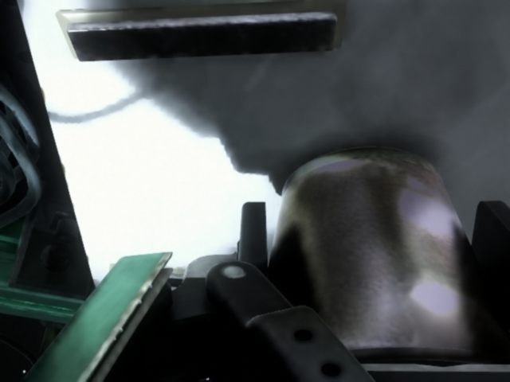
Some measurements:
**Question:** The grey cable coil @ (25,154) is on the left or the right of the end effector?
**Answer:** left

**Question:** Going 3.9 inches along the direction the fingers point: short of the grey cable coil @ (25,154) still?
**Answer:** no

